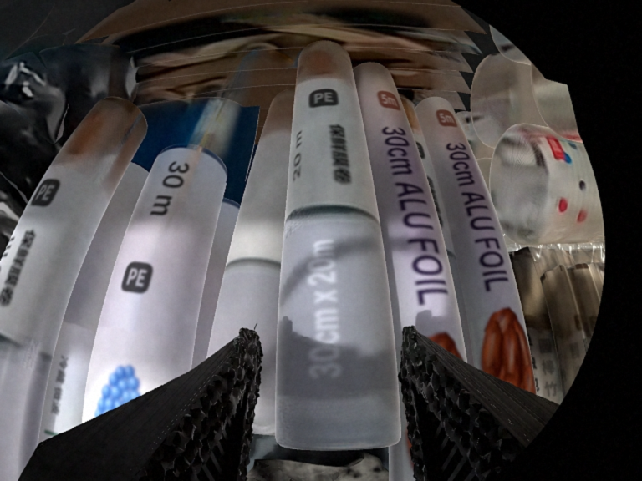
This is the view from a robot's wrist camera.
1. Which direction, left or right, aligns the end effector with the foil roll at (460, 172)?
right
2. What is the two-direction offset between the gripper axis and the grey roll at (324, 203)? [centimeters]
left by 0.2 cm / up by 3.5 cm
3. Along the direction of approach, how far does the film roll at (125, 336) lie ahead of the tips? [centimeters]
~2.1 cm
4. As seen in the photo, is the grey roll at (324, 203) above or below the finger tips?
above
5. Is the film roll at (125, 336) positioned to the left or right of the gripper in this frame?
left
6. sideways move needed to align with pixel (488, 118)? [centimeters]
right by 12.7 cm
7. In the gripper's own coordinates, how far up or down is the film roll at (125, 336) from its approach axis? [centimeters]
down by 2.1 cm
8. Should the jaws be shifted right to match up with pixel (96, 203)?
no
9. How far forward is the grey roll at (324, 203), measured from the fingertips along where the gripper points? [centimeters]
~4.3 cm
